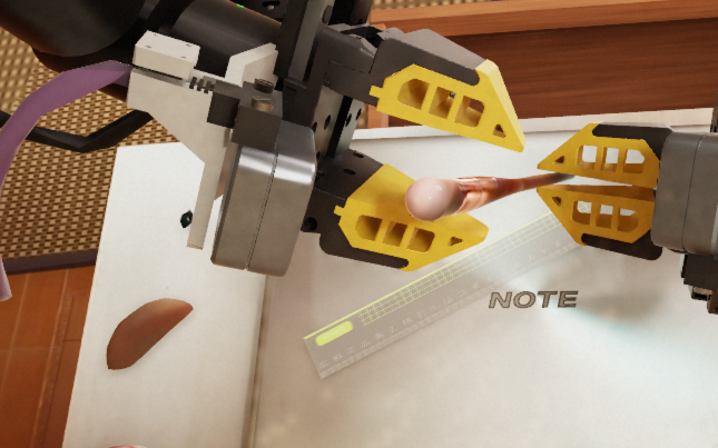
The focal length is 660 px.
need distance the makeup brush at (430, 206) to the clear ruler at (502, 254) 8.2 inches
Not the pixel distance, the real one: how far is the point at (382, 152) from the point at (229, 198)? 11.3 inches
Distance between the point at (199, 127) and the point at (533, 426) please 10.9 inches
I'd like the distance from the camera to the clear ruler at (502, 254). 16.7 inches
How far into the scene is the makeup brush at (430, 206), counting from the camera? 9.0 inches
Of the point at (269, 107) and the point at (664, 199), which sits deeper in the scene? the point at (664, 199)
